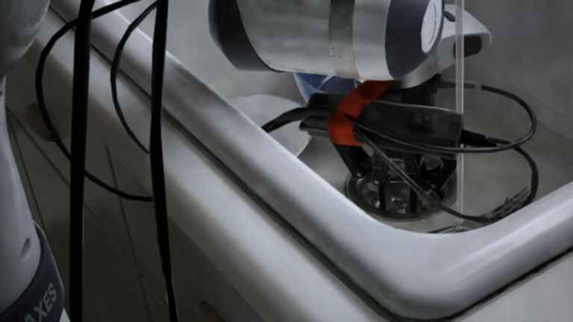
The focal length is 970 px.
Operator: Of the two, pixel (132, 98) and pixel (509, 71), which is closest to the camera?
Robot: Pixel (132, 98).
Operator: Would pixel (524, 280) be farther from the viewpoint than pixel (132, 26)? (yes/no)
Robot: No.
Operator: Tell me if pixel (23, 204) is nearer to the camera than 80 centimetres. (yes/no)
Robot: Yes.
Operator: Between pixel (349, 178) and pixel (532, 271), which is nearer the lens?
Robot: Pixel (532, 271).
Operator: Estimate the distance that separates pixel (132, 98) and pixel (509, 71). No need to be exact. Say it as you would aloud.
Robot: Forty-three centimetres.
